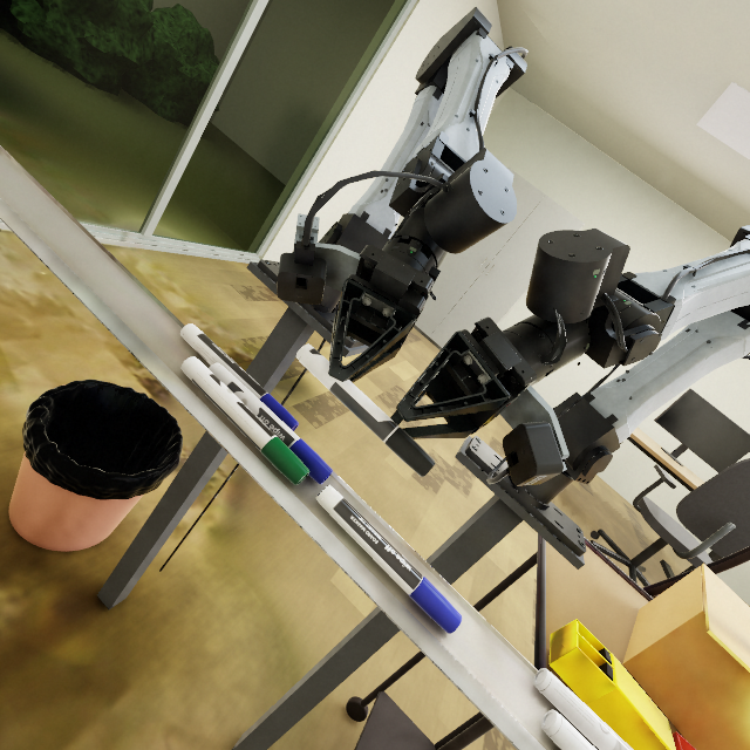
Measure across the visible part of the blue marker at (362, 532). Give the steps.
Physical size: about 10.0 cm
Edge pixels: (321, 491), (417, 587)
Size in pixels = sqrt((417 - 321)^2 + (587 - 491)^2) = 136 px
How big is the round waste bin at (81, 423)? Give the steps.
Physical size: about 37.3 cm
Edge pixels: (83, 548), (111, 383)
Size in pixels = sqrt((111 - 83)^2 + (548 - 383)^2) = 167 px
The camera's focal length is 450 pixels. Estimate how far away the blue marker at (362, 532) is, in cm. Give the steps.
Depth = focal length * physical size / size in pixels = 450 * 10.0 / 136 = 33.1 cm
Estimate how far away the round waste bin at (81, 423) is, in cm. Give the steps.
Depth = focal length * physical size / size in pixels = 450 * 37.3 / 167 = 100.5 cm
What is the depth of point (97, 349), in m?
1.553
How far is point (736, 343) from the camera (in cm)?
52.0
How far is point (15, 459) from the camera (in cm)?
108.0
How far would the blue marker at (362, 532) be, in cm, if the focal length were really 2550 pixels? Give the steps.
Depth = focal length * physical size / size in pixels = 2550 * 10.0 / 136 = 187.5 cm
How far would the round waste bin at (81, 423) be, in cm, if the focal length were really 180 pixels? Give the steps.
Depth = focal length * physical size / size in pixels = 180 * 37.3 / 167 = 40.2 cm
